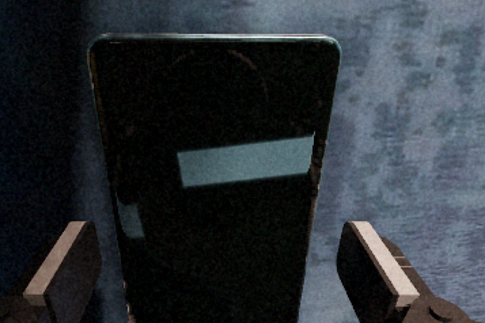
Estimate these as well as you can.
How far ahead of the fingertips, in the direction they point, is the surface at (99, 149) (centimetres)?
1.1 centimetres.
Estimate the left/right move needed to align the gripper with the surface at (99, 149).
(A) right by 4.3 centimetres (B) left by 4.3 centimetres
(B) left by 4.3 centimetres
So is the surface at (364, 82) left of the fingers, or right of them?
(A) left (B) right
(B) right
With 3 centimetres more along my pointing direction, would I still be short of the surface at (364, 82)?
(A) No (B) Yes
(A) No
